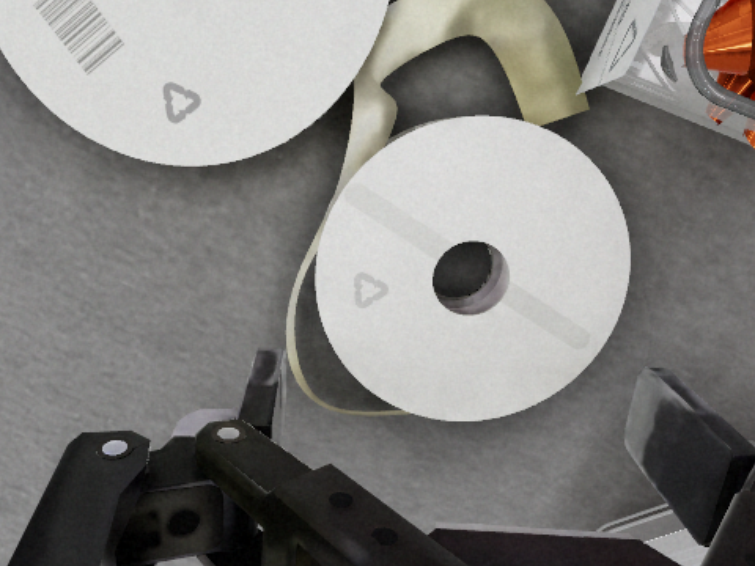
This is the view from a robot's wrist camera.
Q1. What distance is the white spool at (522, 173) from the camera at? Answer in millimetres. Number only.
A1. 163

Q2. How much more forward travel do the fingers need to be level with the point at (365, 186)? Answer in millimetres. Number only.
A2. 11

Q3. What direction, left or right, puts the gripper in line with the white spool at (522, 173)?
A3. right

